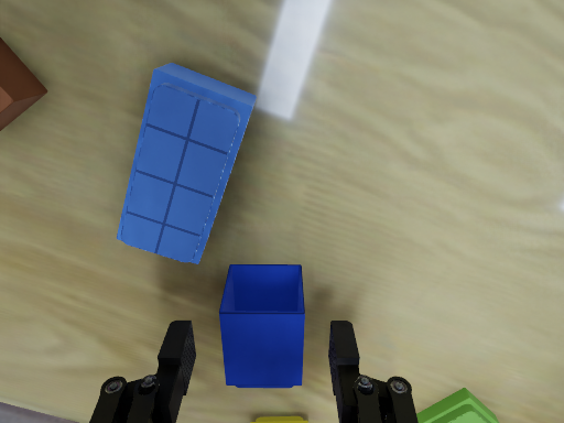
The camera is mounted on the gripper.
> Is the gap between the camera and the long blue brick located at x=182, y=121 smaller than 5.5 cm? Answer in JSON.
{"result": false}
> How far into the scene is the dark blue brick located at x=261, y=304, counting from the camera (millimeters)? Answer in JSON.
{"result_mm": 176}
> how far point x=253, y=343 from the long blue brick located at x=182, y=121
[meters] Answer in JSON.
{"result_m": 0.085}
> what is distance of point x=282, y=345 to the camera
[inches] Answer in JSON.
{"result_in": 5.8}
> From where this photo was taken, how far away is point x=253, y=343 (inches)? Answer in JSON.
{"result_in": 5.8}
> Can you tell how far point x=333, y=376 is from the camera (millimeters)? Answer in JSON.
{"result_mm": 135}
